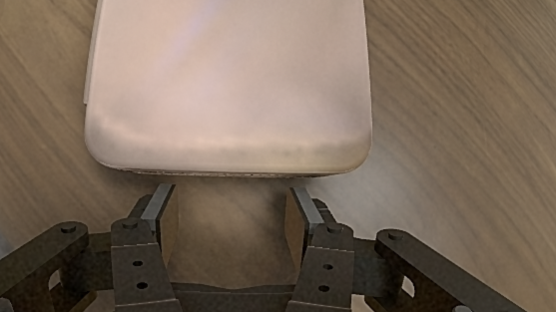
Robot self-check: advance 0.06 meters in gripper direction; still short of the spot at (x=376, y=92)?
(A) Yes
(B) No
B
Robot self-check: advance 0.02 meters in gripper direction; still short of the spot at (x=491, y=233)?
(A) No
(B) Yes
A
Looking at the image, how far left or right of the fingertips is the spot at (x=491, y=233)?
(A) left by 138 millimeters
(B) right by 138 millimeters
B
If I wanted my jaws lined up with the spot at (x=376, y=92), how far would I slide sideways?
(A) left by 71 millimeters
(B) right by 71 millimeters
B
